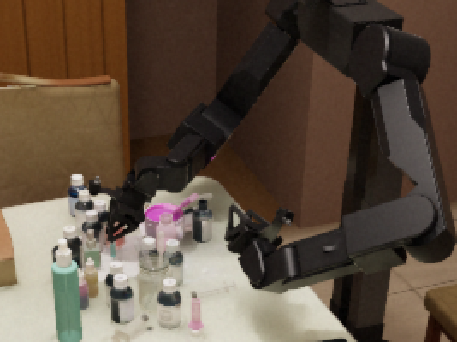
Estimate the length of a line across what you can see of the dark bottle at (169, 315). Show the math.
Real size: about 8.0 cm
Edge pixels: (169, 292), (169, 330)
Apparent size = 330 - 292 = 38 px
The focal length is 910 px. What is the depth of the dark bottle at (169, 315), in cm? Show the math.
Distance = focal length * real size / apparent size = 910 * 8.0 / 38 = 191.6 cm
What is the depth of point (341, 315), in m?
2.365
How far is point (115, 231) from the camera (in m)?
2.062
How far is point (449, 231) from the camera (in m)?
1.545
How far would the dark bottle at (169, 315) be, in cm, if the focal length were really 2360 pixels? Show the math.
Distance = focal length * real size / apparent size = 2360 * 8.0 / 38 = 496.8 cm
